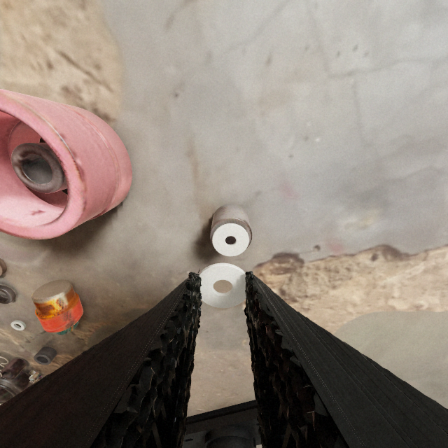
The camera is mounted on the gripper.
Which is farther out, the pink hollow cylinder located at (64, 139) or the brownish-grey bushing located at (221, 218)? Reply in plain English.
Between the pink hollow cylinder located at (64, 139) and the brownish-grey bushing located at (221, 218), the object deeper in the scene is the brownish-grey bushing.

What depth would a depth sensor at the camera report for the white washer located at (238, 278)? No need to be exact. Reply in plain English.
From where the picture was taken, the white washer located at (238, 278) is about 3 inches away.

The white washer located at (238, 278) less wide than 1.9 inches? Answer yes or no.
Yes.

